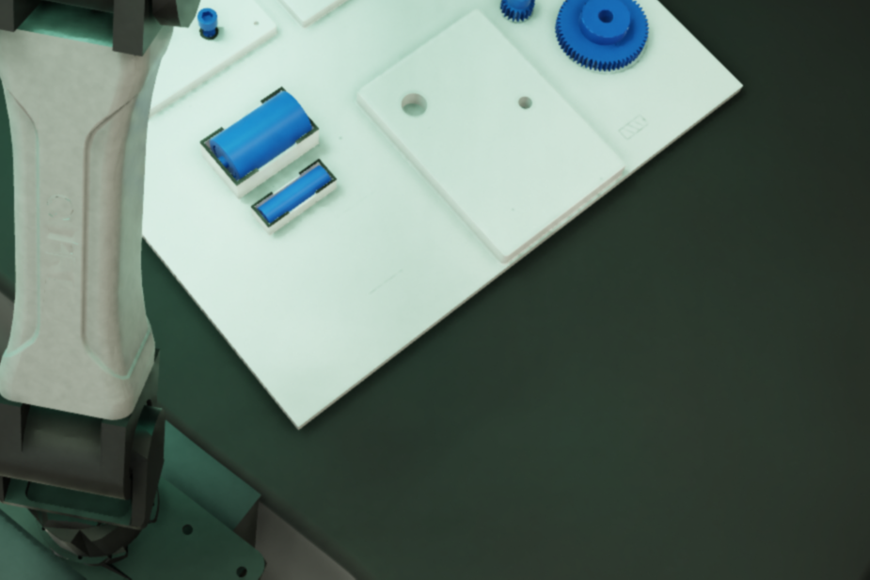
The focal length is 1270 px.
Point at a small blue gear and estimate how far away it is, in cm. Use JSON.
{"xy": [521, 1], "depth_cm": 85.6}
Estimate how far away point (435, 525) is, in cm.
75.3
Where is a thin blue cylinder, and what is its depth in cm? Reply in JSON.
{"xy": [286, 196], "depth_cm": 80.0}
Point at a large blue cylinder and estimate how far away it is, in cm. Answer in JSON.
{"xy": [257, 132], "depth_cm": 79.5}
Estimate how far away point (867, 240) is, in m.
0.838
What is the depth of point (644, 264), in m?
0.822
